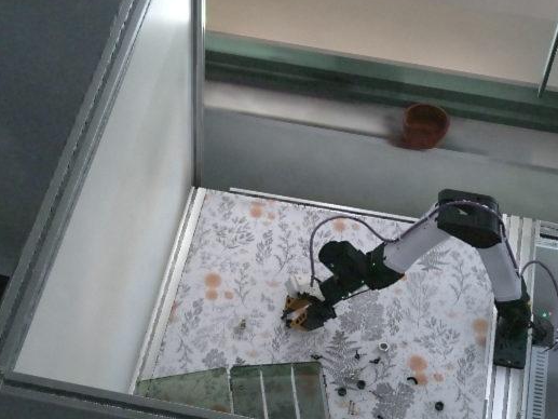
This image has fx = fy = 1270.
how far away is the spot at pixel (x=373, y=254) from the camera in this shot
Answer in metres. Answer in a sentence. Answer: The distance between the lens and the spot at pixel (x=373, y=254) is 2.69 m.
Estimate the camera's range to the red pot @ (x=419, y=130). Answer in metres. Answer in a sentence. Answer: Along the camera's viewing axis, the red pot @ (x=419, y=130) is 3.08 m out.
Is the spot at pixel (x=75, y=127) or is the spot at pixel (x=461, y=143) the farther one from the camera? Answer in a sentence. Answer: Of the spot at pixel (x=75, y=127) and the spot at pixel (x=461, y=143), the more remote from the camera is the spot at pixel (x=461, y=143).
what depth is the spot at pixel (x=426, y=122) at
Answer in metres. Answer in a sentence. Answer: From the viewpoint of this photo, the spot at pixel (x=426, y=122) is 3.10 m away.
what is distance of the spot at pixel (x=437, y=266) to the camera
Answer in metres. Answer in a sentence. Answer: The z-distance from the camera to the spot at pixel (x=437, y=266) is 2.93 m.
Distance of the spot at pixel (x=326, y=352) from the lens, in metres? Answer in a sentence. Answer: As far as I can tell, the spot at pixel (x=326, y=352) is 2.76 m from the camera.
